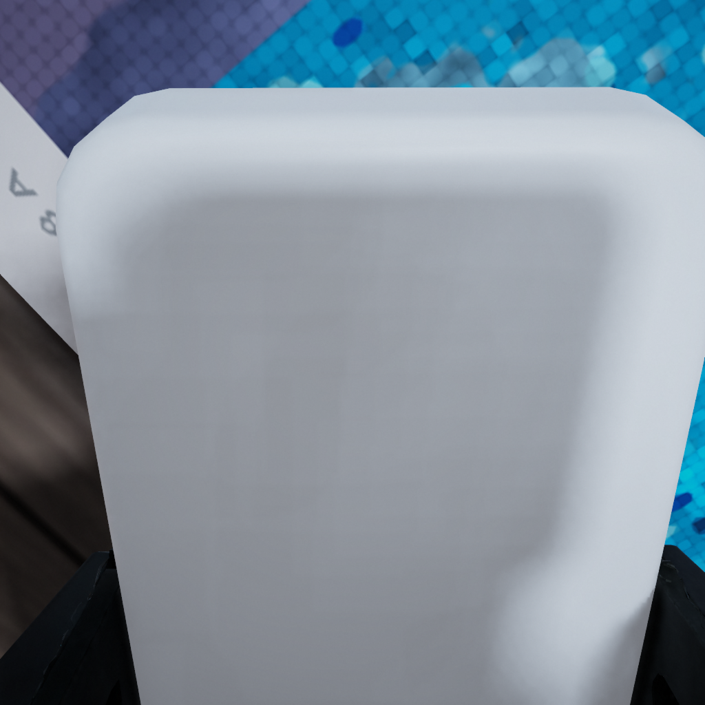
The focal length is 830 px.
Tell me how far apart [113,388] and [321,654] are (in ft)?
0.128

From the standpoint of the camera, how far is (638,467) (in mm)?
81

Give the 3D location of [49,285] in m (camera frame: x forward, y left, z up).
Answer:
(0.141, 0.051, 0.011)

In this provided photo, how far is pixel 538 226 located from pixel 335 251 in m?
0.017

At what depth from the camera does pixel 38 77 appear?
0.127 metres

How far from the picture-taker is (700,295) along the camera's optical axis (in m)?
0.073

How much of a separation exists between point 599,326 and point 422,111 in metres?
0.024

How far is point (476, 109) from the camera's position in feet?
0.226

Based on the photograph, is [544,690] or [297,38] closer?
[544,690]

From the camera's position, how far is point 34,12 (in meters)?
0.123

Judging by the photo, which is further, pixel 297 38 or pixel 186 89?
pixel 297 38

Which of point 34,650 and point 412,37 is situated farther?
point 412,37

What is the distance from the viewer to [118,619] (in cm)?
9.0

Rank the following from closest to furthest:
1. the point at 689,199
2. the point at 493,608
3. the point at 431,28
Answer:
the point at 689,199, the point at 493,608, the point at 431,28

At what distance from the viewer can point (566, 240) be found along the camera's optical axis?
2.76 inches

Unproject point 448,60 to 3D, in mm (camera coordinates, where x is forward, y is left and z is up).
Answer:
(126, -15, 44)

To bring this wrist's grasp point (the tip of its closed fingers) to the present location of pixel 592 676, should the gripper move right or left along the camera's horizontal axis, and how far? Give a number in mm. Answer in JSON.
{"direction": "right", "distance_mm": 23}

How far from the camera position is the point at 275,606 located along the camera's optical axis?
0.292 feet

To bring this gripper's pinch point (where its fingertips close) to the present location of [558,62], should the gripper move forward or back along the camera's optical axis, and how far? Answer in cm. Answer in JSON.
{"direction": "forward", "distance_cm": 2.6}

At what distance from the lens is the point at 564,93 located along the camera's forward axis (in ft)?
0.244

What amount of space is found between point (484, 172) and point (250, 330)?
24 mm

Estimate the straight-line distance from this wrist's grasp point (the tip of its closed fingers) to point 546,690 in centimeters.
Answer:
2.2

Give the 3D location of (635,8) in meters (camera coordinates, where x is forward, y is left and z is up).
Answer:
(0.123, -0.042, 0.051)

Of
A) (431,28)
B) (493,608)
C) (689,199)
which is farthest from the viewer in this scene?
(431,28)

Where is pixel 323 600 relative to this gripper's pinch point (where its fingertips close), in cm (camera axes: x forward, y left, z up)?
(-1.2, 0.7, 0.2)
